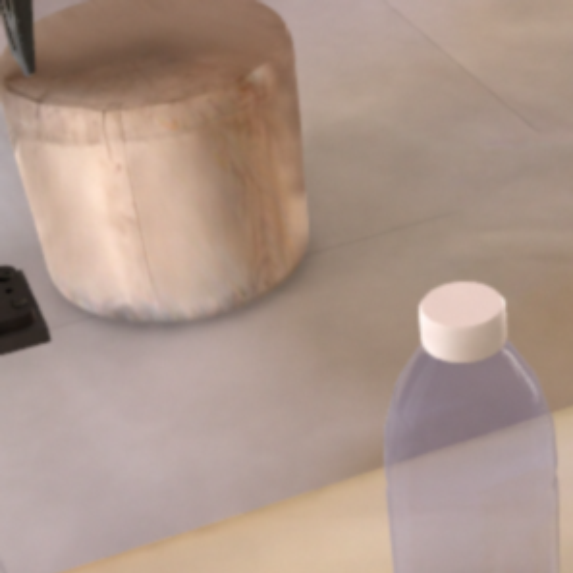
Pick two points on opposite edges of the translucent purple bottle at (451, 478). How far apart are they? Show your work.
True size ≈ 6.2 cm
Edges: (385, 480), (557, 477)
Apparent size = √((557 − 385)² + (480 − 477)²) = 172 px
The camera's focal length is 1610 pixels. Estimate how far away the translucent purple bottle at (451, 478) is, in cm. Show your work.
Depth = focal length × true size ÷ apparent size = 1610 × 6.2 ÷ 172 = 58.0 cm
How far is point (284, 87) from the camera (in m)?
1.70
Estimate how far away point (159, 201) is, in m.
1.65
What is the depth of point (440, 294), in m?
0.56
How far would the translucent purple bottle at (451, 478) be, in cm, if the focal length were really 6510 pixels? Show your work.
Depth = focal length × true size ÷ apparent size = 6510 × 6.2 ÷ 172 = 234.7 cm
